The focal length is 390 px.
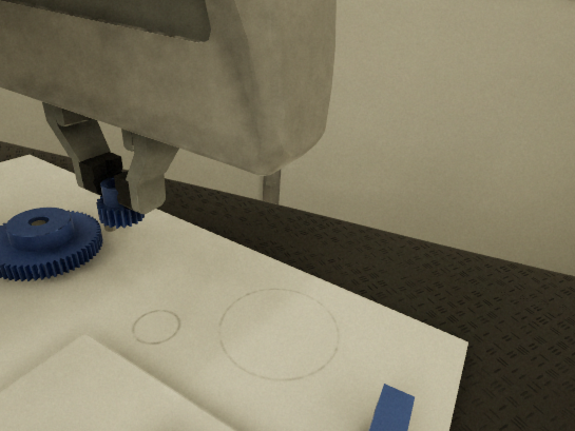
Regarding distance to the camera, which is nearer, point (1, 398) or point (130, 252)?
point (1, 398)

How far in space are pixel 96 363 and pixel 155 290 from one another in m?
0.062

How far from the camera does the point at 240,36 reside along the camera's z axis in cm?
10.9

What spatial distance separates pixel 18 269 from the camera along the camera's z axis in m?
0.211

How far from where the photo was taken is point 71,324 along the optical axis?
0.631ft

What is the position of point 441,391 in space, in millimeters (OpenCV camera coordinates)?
(71, 81, 176)

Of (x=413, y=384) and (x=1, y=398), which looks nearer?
(x=1, y=398)

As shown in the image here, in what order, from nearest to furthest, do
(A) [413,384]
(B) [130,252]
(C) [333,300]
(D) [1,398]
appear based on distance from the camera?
(D) [1,398], (A) [413,384], (C) [333,300], (B) [130,252]

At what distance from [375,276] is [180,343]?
0.432ft

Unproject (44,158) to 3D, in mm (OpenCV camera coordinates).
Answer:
(-225, -53, 365)

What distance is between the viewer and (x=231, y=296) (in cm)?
21.9

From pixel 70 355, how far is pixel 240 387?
72 mm

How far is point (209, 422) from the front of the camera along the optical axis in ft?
0.464

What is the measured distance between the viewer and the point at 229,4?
0.106m

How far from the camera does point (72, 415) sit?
0.457 feet

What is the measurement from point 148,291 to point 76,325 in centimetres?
3.8

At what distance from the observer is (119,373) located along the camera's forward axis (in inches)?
6.13

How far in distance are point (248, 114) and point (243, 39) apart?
22 mm

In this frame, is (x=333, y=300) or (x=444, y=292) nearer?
(x=333, y=300)

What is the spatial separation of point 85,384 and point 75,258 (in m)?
0.096

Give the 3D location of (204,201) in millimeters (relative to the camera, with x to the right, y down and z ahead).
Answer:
(-68, -11, 320)

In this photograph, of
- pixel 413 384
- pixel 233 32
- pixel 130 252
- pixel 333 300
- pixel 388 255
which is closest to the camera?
pixel 233 32

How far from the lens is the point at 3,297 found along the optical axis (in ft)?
0.668
